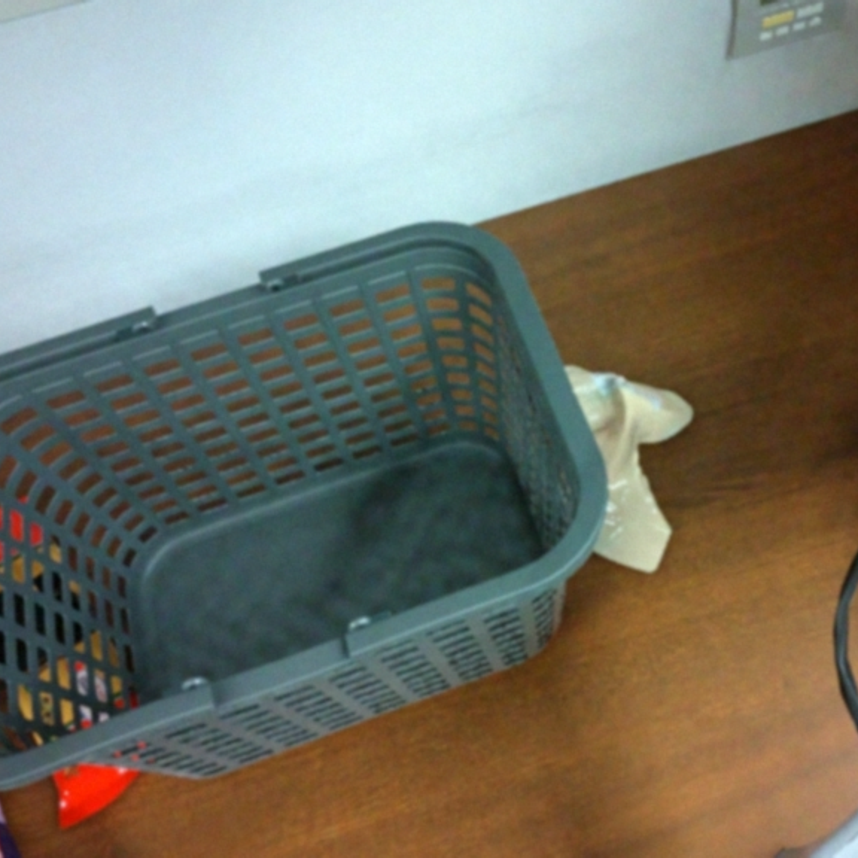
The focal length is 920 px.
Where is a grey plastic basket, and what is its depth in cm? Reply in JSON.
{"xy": [216, 672], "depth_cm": 78.7}
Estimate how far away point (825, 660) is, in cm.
77.9
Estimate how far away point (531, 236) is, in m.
1.04
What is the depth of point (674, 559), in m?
0.83
